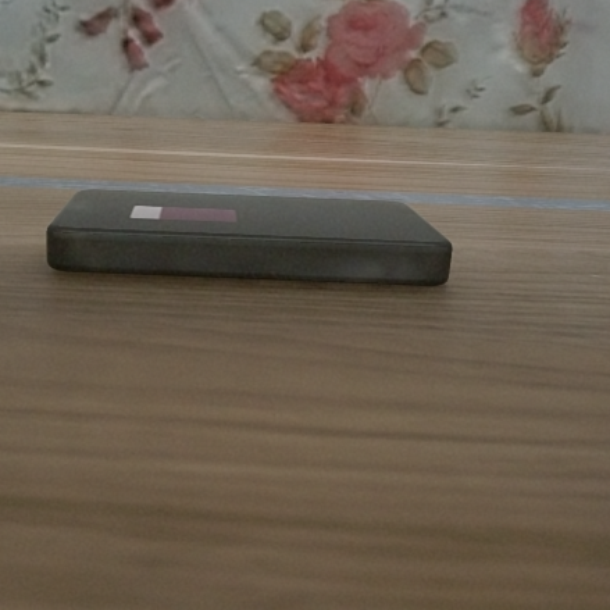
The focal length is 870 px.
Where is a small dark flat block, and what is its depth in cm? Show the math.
Location: (378, 246)
Edge pixels: (47, 229), (451, 245)
Size in pixels = √((451 − 47)² + (245 − 229)²) = 404 px
Physical size ≈ 9.5 cm
Depth = focal length × physical size ÷ size in pixels = 870 × 9.5 ÷ 404 = 20.5 cm
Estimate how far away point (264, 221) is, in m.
0.22
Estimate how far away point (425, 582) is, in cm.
9.5
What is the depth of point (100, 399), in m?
0.14
